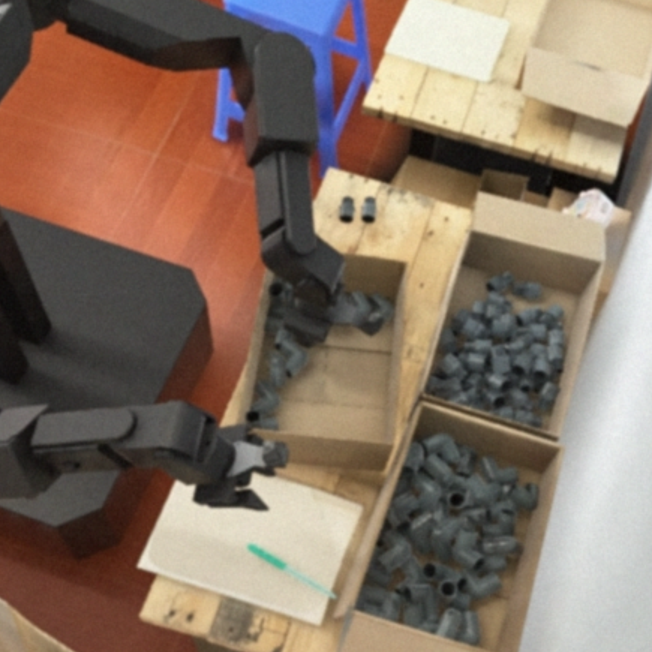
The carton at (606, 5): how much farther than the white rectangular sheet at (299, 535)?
0.62m
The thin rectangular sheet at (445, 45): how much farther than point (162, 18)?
0.57m
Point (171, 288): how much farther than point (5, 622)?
0.83m
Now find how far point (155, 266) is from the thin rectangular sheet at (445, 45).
0.74m
